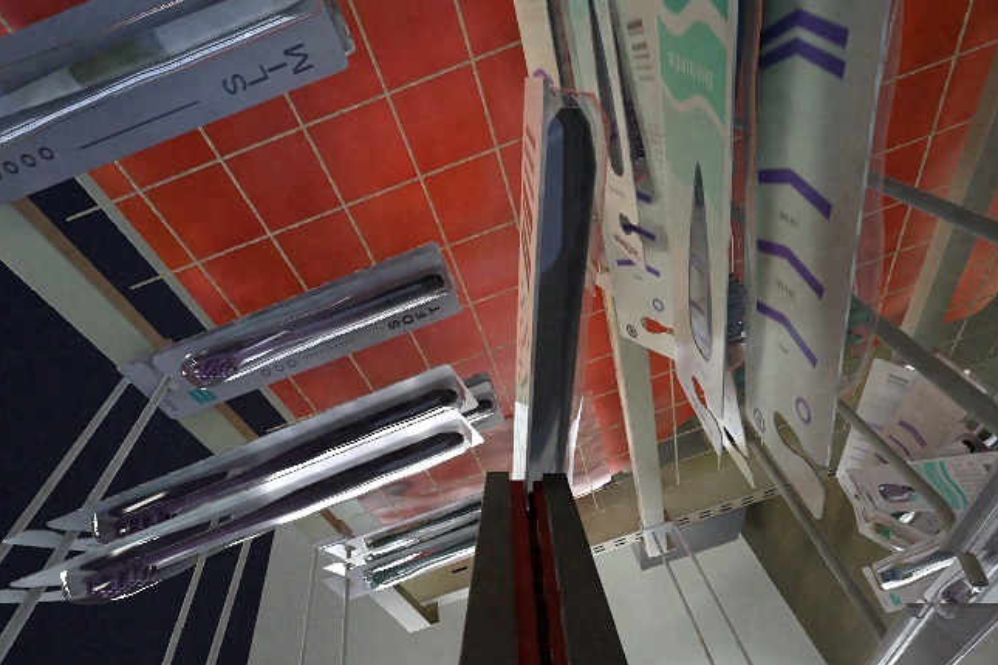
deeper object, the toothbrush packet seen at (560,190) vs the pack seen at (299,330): the pack
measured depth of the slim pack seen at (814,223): 4.3 inches
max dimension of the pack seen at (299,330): 8.2 inches
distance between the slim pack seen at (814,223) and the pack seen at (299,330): 11.4 inches
